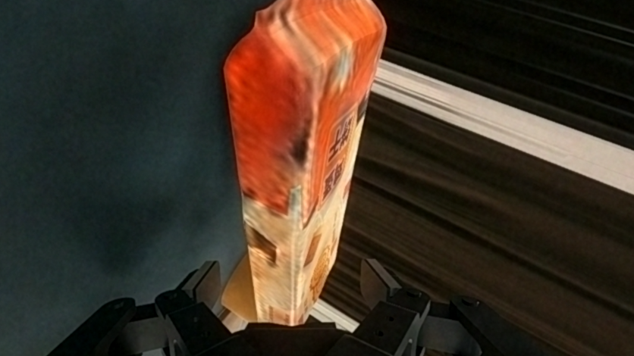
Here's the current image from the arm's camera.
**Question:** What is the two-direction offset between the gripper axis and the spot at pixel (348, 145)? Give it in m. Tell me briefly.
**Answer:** You'd move 0.036 meters right and 0.077 meters up.

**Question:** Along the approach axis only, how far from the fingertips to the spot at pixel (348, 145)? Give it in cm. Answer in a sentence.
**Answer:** Ignoring sideways offset, the spot at pixel (348, 145) is ahead of the fingertips along the gripper's pointing direction by 1.3 centimeters.

